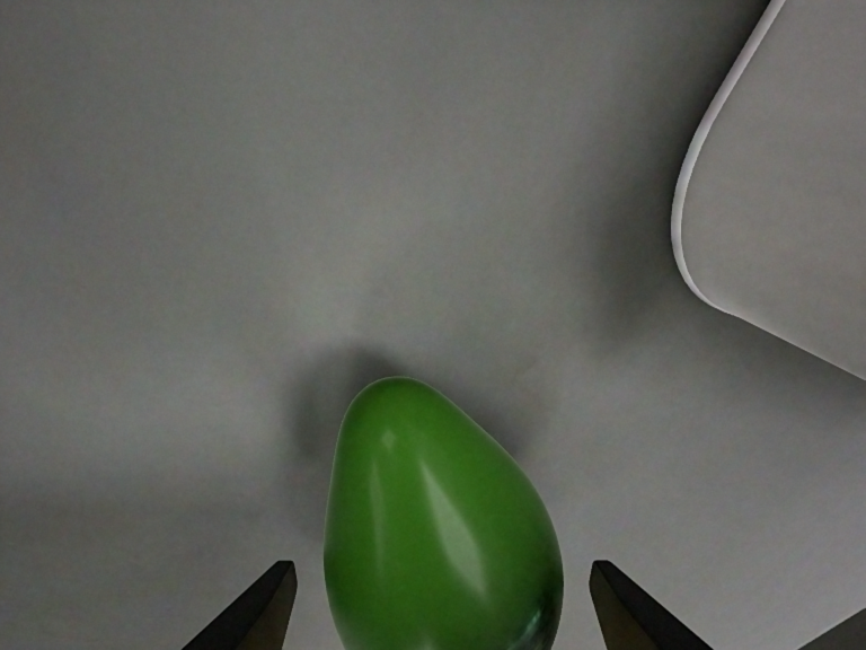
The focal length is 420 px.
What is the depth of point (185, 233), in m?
0.085
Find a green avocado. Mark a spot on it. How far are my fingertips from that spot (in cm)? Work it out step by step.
Where the fingertips would meet: at (443, 568), depth ≈ 11.0 cm
Green avocado: at (458, 507), depth ≈ 7.9 cm
Ahead = object depth − fingertip depth = 7.9 − 11.0 = -3.1 cm
Right of the fingertips ≈ 0.2 cm
Down from the fingertips ≈ -2.9 cm
Distance = √(ahead² + right² + down²) = √((-3.1)² + 0.2² + (-2.9)²) = 4.2 cm
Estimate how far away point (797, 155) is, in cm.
7.7
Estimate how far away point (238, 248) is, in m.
0.088
